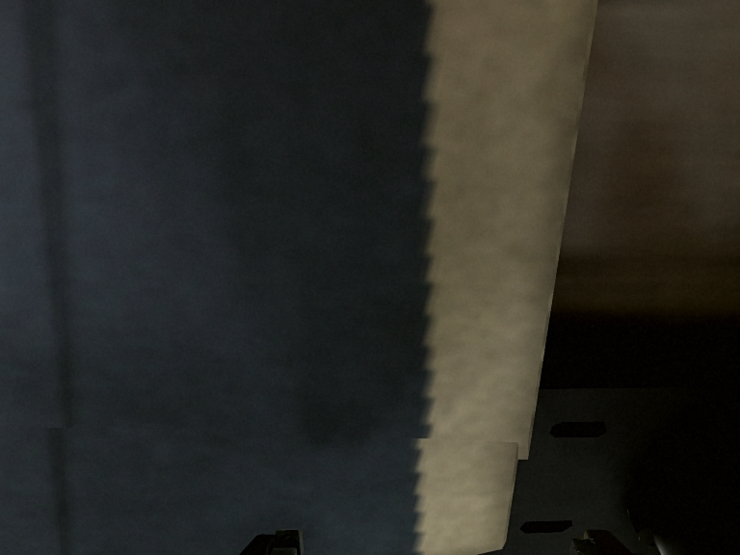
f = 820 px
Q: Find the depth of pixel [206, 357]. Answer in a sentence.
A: The camera is 97 millimeters from pixel [206, 357].
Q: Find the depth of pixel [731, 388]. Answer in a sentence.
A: The camera is 211 millimeters from pixel [731, 388].
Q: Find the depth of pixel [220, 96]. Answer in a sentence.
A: The camera is 78 millimeters from pixel [220, 96].
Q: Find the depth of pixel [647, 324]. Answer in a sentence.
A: The camera is 245 millimeters from pixel [647, 324].
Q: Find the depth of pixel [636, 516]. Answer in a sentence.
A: The camera is 232 millimeters from pixel [636, 516].
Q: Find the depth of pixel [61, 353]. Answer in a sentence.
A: The camera is 94 millimeters from pixel [61, 353].
